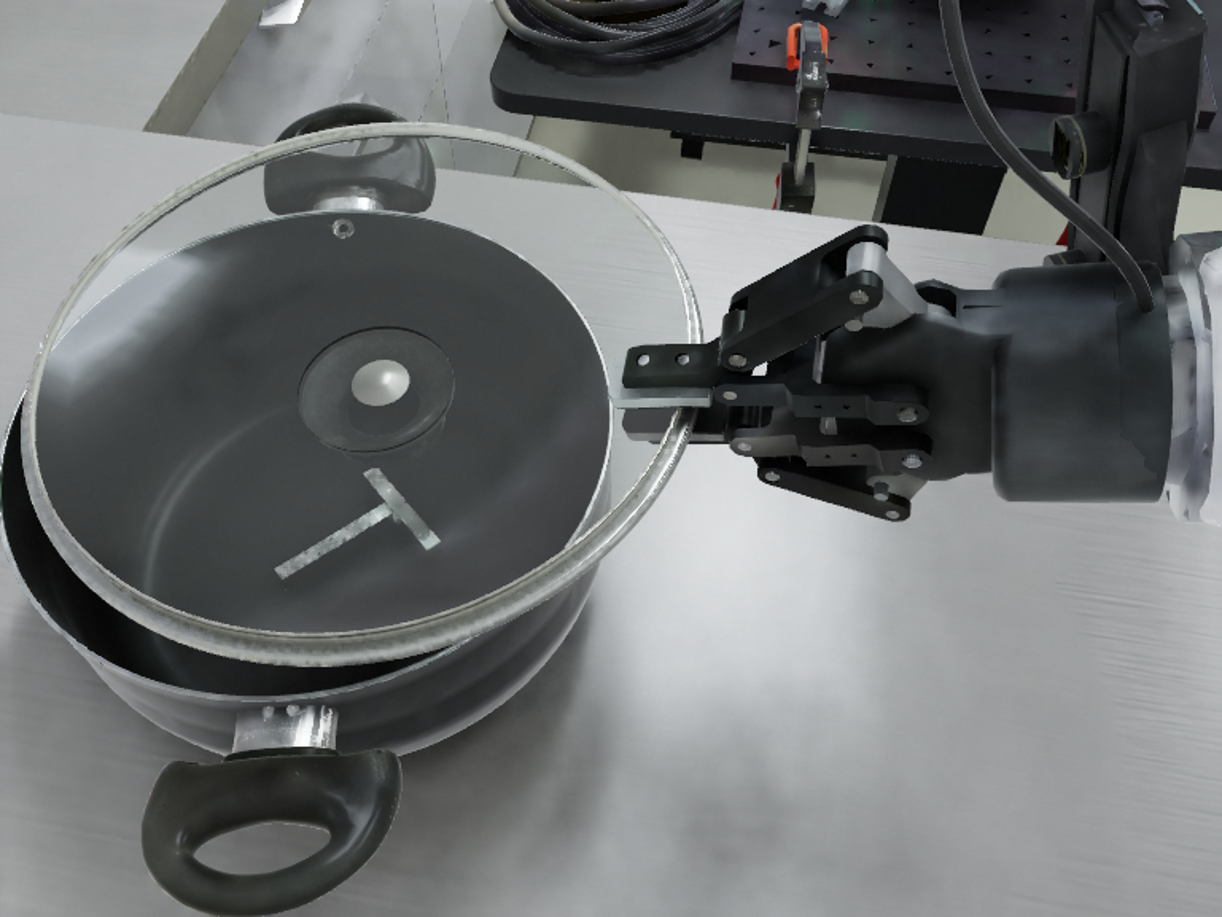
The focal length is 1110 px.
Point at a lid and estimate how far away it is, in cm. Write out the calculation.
Position in the image: (245, 379)
Opposite edges: (31, 504), (691, 284)
Span in pixels = sqrt((691 - 31)^2 + (504 - 284)^2) = 696 px
Real span ≈ 24.5 cm
Distance from the camera = focal length * real span / span in pixels = 1110 * 24.5 / 696 = 39.1 cm
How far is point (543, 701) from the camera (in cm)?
48.4
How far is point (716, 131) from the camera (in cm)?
72.0
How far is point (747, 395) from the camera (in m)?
0.36
